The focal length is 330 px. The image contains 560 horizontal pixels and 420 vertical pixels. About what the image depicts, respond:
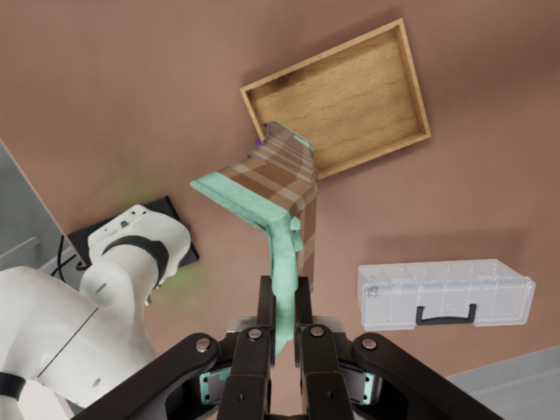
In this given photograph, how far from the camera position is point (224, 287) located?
0.830 m

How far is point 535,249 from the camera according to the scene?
0.790 m

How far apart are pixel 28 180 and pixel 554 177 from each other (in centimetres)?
118.4

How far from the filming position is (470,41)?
25.25 inches

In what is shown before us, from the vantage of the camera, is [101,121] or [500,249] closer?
[101,121]

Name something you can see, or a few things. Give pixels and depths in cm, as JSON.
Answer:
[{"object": "clear plastic storage box", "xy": [494, 281], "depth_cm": 69.7}, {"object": "trousers", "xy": [275, 171], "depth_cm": 23.3}]

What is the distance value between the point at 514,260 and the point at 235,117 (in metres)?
0.749

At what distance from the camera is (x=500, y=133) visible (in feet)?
2.295

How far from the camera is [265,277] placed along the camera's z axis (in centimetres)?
16.1

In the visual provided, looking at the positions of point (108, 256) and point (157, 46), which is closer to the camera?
point (108, 256)

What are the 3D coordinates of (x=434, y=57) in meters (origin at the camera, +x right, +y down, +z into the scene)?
(0.309, -0.305, 0.651)

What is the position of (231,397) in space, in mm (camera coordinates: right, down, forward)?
(-13, 51, 89)

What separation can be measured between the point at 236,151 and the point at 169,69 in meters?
0.209

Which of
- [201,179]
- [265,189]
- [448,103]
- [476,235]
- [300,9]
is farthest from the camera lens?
[476,235]

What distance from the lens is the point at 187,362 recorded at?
0.348 feet

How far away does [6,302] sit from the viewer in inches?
15.21

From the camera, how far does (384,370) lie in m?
0.104

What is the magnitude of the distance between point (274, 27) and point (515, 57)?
48.4cm
